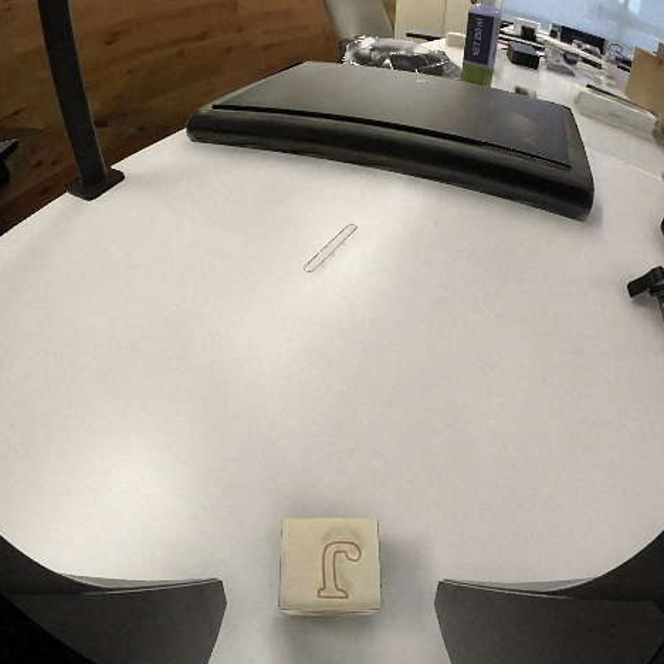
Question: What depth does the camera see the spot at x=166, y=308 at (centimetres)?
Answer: The camera is 21.8 cm from the spot at x=166, y=308.

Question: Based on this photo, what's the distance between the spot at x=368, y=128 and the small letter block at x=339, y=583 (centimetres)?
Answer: Estimated: 33.0 cm.

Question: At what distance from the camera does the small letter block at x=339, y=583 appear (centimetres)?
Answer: 10.3 cm, roughly.

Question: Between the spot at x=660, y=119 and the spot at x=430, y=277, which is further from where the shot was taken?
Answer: I think the spot at x=660, y=119.

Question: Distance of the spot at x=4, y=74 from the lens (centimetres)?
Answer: Somewhere near 102.2 cm.

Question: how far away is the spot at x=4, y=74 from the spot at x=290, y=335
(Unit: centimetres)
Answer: Best guess: 178.7 cm.

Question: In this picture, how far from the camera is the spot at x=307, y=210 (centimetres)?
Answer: It's roughly 28.4 cm from the lens.

